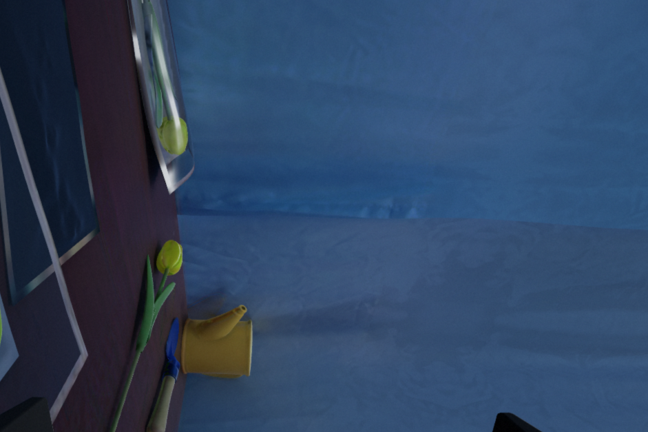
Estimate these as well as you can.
TCP approach offset of point column 80, row 49 = 26.7 centimetres
point column 80, row 49 vert. offset from the gripper axis, wrist cam = 7.0 centimetres up
point column 122, row 205 separation from fingertips = 36.7 centimetres
point column 119, row 220 left-right relation to gripper = left
side shift to align with point column 80, row 49 = 13.6 centimetres to the left
fingertips to point column 119, row 220 along approach axis = 31.7 centimetres
